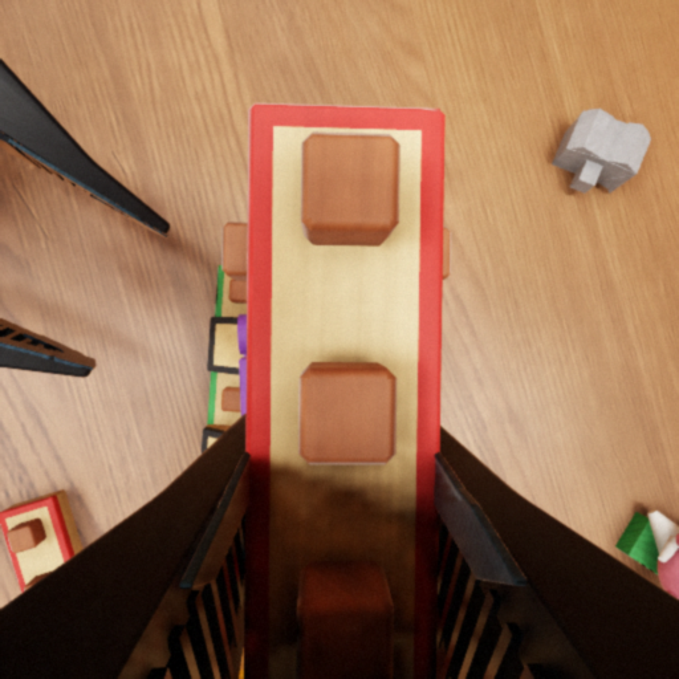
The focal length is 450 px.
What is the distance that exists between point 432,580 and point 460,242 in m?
0.262

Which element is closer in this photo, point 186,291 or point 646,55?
point 186,291

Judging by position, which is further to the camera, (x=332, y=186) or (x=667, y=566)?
(x=667, y=566)

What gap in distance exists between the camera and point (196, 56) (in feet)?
0.937

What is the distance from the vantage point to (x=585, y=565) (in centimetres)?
4.7

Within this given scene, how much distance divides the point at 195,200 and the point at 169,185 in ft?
0.062

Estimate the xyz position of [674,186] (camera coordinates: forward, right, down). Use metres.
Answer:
(0.320, 0.238, -0.109)

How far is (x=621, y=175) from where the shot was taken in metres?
0.290

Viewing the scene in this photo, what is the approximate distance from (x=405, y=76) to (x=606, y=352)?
0.767 feet

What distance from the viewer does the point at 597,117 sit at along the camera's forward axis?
280mm

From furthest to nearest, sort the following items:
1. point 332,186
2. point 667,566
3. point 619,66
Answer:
point 619,66 > point 667,566 > point 332,186

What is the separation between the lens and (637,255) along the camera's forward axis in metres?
0.317

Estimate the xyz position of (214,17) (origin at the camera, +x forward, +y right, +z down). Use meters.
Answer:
(0.287, -0.080, -0.205)

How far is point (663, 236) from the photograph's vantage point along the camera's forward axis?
1.046ft

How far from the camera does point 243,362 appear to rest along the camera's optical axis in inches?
6.38

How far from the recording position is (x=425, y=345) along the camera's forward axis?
7.2 centimetres

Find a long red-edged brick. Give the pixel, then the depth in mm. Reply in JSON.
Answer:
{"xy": [312, 183], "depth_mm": 60}

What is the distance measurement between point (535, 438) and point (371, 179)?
11.59 inches
